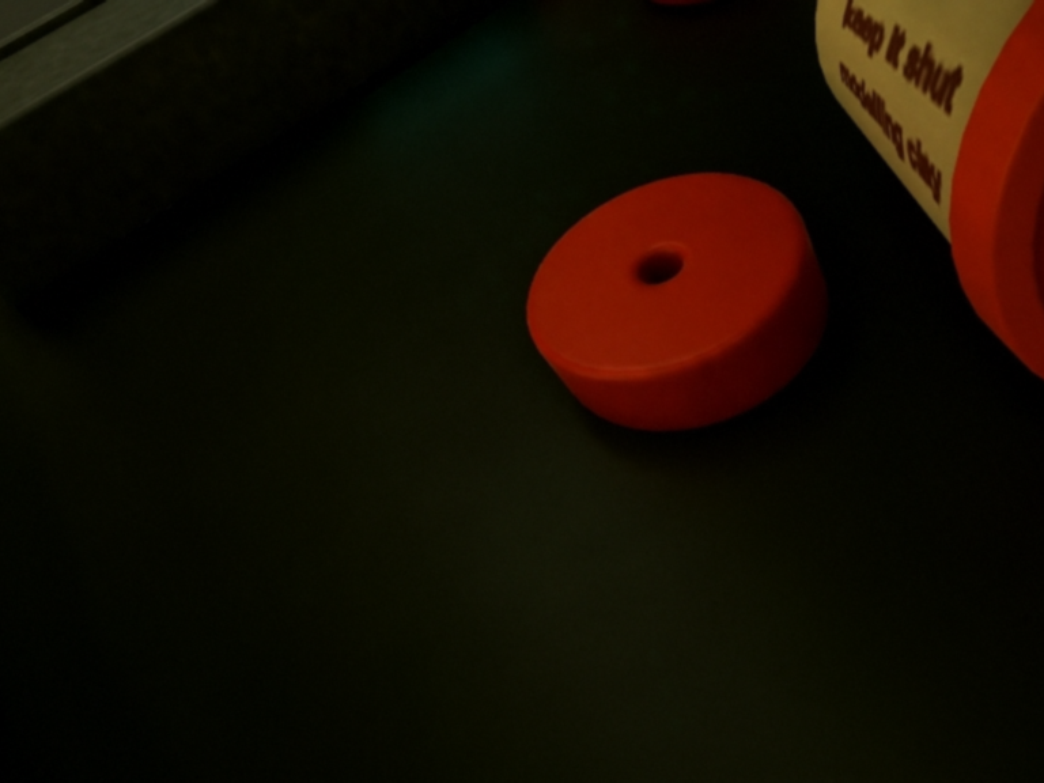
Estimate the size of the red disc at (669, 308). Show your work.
True size ~ 3.4 cm
Edge pixels: (541, 354), (815, 256)
Size in the image = sqrt((815 - 541)**2 + (354 - 256)**2) = 291 px
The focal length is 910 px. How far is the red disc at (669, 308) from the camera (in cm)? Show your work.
Distance from the camera = focal length * true size / size in the image = 910 * 3.4 / 291 = 10.6 cm
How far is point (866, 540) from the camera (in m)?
0.094
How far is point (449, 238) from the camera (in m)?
0.151
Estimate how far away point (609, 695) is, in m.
0.091
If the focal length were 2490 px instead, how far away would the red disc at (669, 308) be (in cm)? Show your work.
Distance from the camera = focal length * true size / size in the image = 2490 * 3.4 / 291 = 29.1 cm
